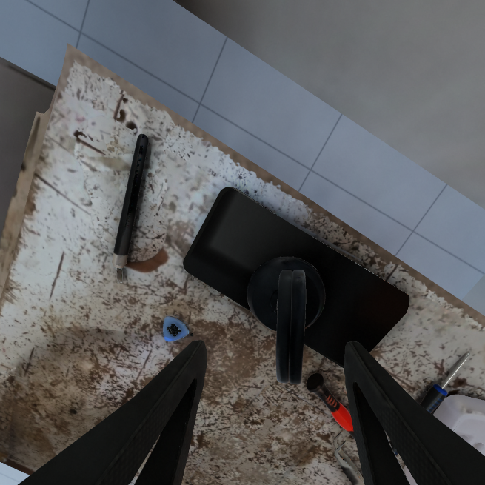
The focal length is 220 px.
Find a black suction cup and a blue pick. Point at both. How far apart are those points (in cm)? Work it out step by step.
Black suction cup: pixel (283, 307), depth ≈ 9.7 cm
Blue pick: pixel (179, 323), depth ≈ 18.5 cm
Offset in the image plane ≈ 8.8 cm
Depth offset = 18.5 - 9.7 = 8.8 cm
Total distance = √(offset in the image plane² + depth offset²) = √(8.8² + 8.8²) = 12.4 cm
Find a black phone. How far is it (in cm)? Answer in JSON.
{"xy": [235, 249], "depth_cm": 15.5}
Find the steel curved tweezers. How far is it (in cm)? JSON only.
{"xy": [359, 482], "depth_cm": 20.8}
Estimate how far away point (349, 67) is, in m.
0.54
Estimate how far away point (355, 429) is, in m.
0.09
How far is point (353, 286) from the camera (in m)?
0.15
